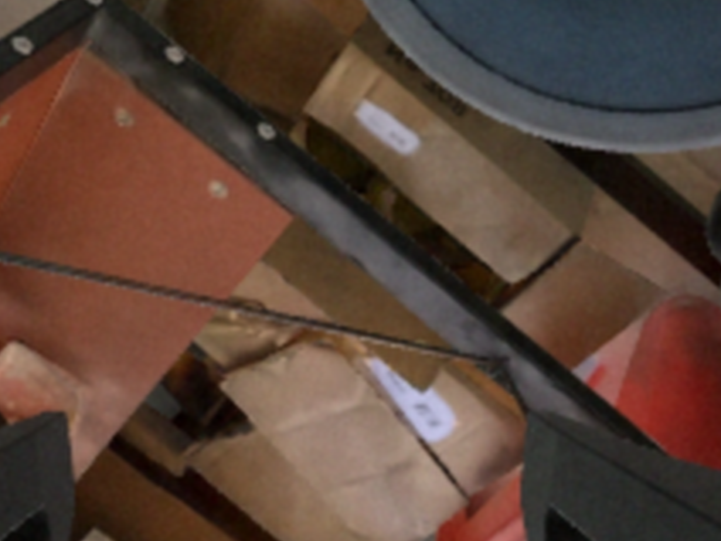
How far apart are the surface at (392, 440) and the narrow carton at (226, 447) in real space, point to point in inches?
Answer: 6.6 inches.
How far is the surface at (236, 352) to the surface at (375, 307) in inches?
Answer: 5.7 inches.
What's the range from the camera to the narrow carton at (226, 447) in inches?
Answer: 38.1 inches.
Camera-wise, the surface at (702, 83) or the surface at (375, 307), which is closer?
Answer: The surface at (702, 83).
